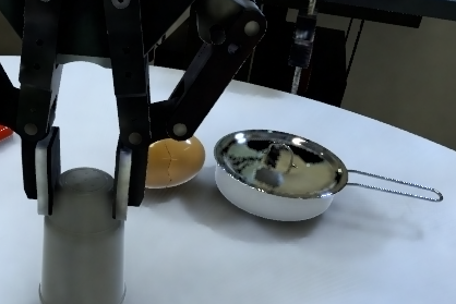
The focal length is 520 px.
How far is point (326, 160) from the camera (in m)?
0.404
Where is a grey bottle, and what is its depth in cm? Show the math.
Pixel: (79, 277)
Opposite edges: (42, 246), (124, 246)
Apparent span = 124 - 42 = 82 px
True span ≈ 3.8 cm
Depth = focal length · true span / apparent span = 520 · 3.8 / 82 = 24.1 cm
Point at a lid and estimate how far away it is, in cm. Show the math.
Pixel: (260, 163)
Opposite edges: (216, 148), (347, 180)
Apparent span = √((347 - 216)² + (180 - 148)²) = 135 px
True span ≈ 9.9 cm
Depth = focal length · true span / apparent span = 520 · 9.9 / 135 = 38.1 cm
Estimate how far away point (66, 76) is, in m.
0.560
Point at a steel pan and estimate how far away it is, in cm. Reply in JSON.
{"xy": [273, 207], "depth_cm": 36.2}
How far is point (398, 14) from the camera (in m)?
0.612
